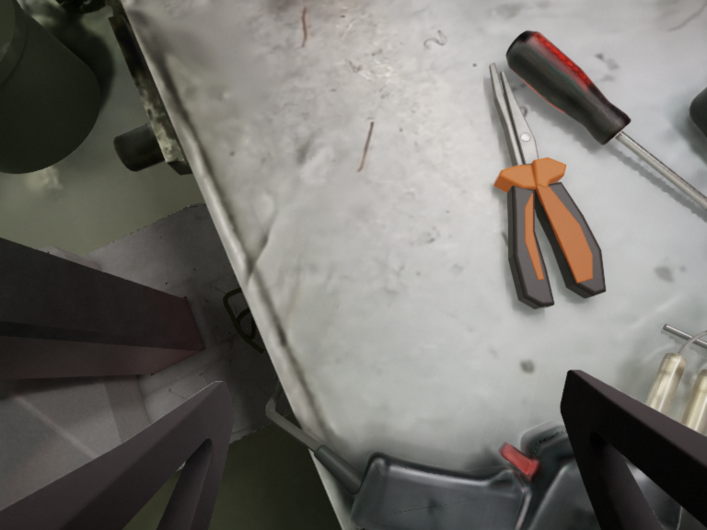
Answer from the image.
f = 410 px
The picture puts the point at (678, 332) at a depth of 25.7 cm.
Comparing the point at (67, 328) and the point at (168, 511), the more distant object is the point at (67, 328).
Between the point at (202, 313) and the point at (376, 462), the one lying at greater depth is the point at (202, 313).
In this image, the depth of the point at (74, 312) is roughly 49.5 cm.
From the lens, the point at (619, 523) is about 8.3 cm away.
